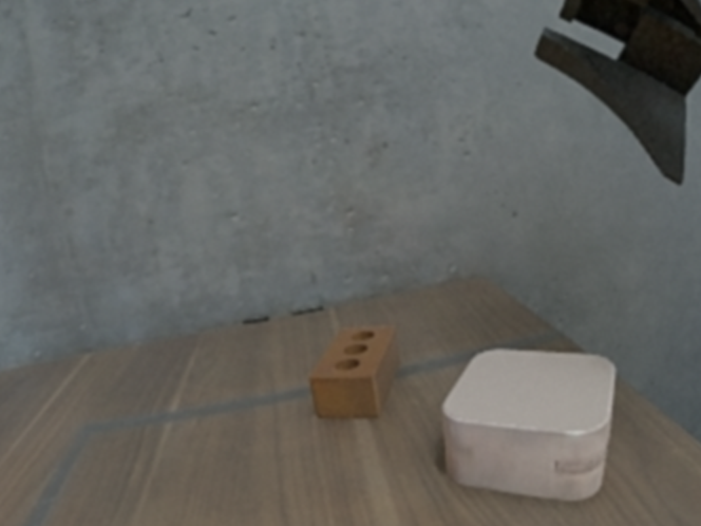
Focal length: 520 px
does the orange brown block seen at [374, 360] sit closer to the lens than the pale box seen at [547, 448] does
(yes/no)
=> No
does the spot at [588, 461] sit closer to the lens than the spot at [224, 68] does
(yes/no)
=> Yes
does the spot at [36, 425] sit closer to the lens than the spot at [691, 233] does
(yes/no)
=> Yes
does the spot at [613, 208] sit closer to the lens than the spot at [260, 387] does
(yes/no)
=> No
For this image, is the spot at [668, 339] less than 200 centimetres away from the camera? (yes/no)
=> Yes
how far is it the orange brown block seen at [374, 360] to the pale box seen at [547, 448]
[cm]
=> Around 17.8 centimetres
